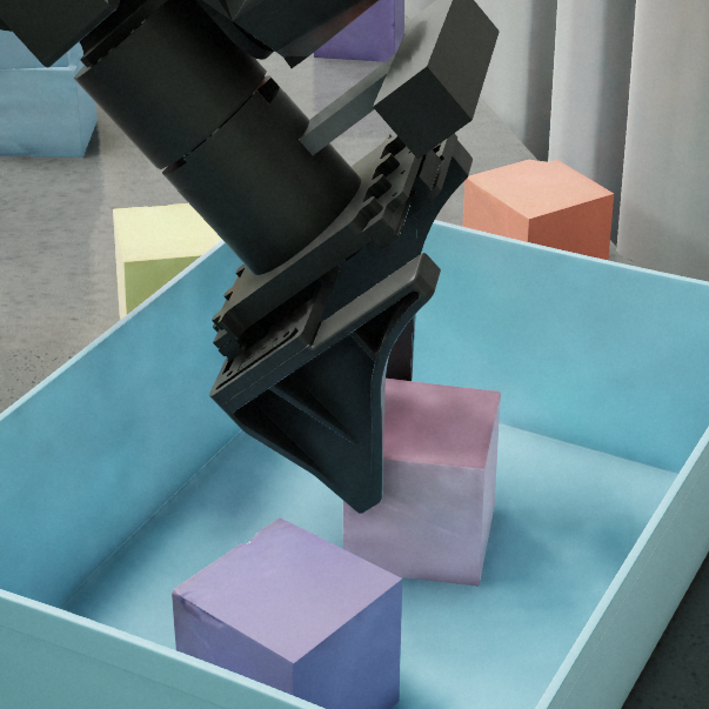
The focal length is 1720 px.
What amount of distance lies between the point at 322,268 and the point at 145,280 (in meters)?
0.229

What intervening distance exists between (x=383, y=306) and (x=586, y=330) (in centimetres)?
19.0

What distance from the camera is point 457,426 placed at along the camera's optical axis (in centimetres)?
72.1

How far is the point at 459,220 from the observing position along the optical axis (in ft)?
3.378

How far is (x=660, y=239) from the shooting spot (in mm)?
969

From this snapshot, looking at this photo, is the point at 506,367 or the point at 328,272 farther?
the point at 506,367

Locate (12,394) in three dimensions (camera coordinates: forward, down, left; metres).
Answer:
(0.863, 0.020, 0.172)

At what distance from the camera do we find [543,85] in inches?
45.60

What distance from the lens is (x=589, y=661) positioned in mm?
571

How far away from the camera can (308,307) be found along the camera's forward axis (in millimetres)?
657

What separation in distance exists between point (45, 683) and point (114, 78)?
0.722 feet

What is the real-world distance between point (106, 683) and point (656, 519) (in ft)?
0.651

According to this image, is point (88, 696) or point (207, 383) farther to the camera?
point (207, 383)

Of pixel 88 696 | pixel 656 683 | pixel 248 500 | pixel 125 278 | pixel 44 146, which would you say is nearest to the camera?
pixel 88 696

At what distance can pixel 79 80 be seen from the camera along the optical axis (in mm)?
647

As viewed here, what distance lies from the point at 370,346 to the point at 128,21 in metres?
0.149

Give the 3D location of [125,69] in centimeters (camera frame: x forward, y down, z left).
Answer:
(63.2, -10.4, 8.4)

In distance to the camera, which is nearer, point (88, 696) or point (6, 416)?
point (88, 696)

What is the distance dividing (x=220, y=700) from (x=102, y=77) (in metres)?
0.237

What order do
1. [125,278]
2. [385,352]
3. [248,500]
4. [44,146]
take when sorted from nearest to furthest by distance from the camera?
[385,352] < [248,500] < [125,278] < [44,146]

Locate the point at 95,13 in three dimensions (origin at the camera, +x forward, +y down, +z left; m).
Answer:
(0.609, -0.121, 0.091)

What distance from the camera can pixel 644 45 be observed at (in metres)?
0.924

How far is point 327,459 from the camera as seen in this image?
68.6 cm
